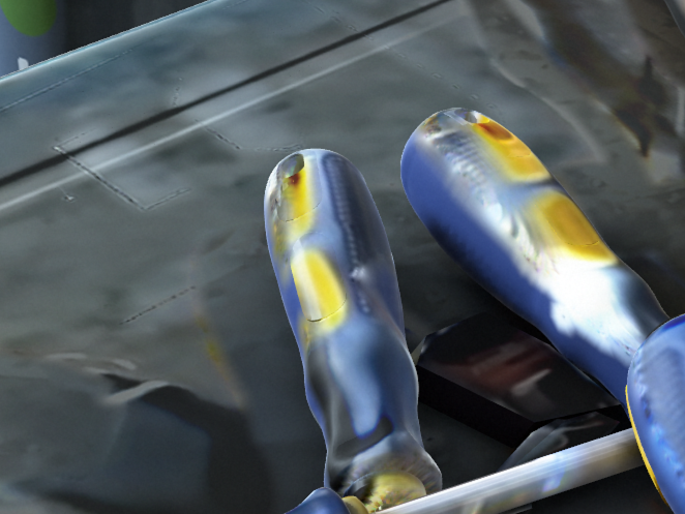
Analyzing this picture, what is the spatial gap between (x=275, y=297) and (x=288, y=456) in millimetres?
48

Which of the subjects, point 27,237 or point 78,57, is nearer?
point 27,237

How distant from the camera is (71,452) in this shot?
15.53 inches

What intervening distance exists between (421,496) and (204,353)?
2.99 inches

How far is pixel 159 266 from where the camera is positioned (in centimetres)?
44.0

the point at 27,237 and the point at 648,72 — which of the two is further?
the point at 648,72

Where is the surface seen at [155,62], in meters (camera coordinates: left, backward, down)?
(0.045, -0.505, -0.046)

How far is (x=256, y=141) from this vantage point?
477 millimetres

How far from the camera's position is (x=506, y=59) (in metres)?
0.503

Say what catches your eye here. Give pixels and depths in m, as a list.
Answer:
- screwdriver (586, 319): 0.394 m

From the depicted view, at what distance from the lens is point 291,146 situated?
0.475 meters

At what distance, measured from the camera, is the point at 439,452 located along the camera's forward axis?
0.392m

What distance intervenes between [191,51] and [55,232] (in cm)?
7.7

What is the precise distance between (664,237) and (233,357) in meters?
0.097

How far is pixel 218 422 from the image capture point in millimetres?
400

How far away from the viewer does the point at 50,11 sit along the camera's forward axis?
1.062m

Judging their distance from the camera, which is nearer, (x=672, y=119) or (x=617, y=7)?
(x=672, y=119)

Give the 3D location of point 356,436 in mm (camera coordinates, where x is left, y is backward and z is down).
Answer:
(-2, -369, 31)
